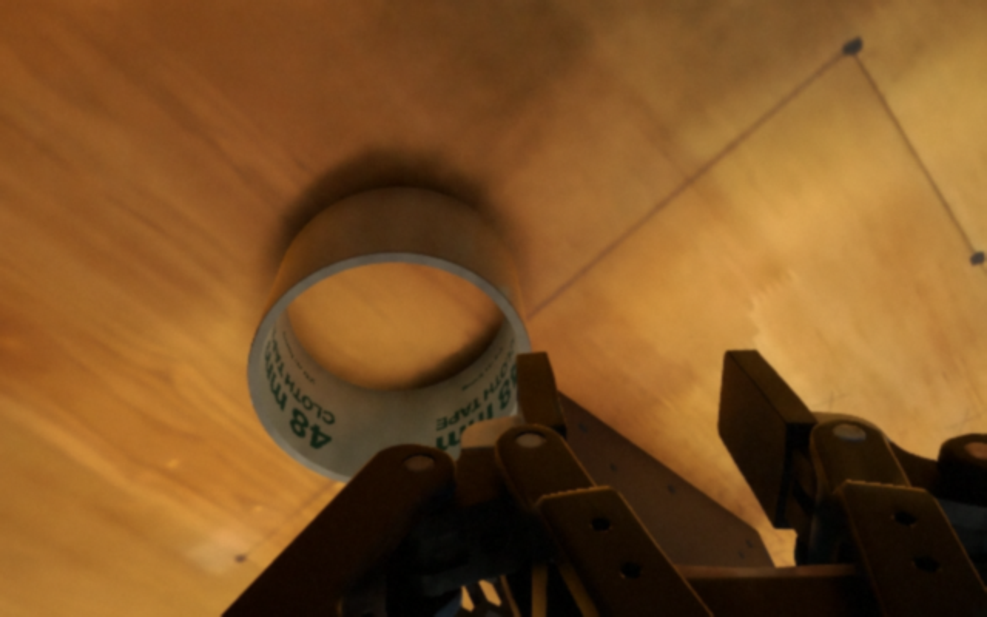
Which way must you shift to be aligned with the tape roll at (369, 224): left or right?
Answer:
left
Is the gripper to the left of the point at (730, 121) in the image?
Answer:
yes
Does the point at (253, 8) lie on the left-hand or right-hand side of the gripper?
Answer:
left
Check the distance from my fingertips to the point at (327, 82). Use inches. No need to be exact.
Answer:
5 inches
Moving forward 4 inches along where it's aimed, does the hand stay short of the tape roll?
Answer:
no
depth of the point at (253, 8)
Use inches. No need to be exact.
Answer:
8 inches
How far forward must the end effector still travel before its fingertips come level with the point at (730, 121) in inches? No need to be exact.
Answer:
4 inches
